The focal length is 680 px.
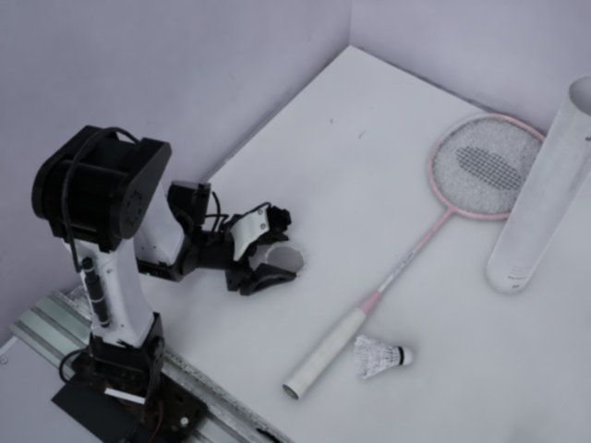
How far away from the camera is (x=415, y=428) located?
931 millimetres

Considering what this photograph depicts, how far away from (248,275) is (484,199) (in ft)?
1.432

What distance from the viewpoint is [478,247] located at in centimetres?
109.6

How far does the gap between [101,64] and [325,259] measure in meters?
0.453

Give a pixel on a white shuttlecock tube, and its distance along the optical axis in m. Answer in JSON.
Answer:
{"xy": [553, 202], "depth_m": 0.855}

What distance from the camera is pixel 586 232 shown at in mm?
1115

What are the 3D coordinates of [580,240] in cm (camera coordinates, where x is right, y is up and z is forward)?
(46.3, -3.1, 110.5)

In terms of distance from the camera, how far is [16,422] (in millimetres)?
923

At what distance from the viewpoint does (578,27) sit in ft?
3.473

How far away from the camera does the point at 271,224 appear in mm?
956

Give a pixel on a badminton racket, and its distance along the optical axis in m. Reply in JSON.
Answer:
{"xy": [319, 363], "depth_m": 0.956}

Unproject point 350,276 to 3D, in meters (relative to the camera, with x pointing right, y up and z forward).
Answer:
(0.086, -0.086, 1.065)

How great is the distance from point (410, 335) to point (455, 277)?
12.8cm

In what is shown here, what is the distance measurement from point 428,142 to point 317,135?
19.9 centimetres

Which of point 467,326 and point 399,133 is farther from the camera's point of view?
point 399,133

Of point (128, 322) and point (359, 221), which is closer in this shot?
point (128, 322)

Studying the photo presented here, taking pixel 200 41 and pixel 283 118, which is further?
pixel 283 118

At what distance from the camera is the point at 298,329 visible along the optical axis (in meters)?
1.013

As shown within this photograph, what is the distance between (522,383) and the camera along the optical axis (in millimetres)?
969
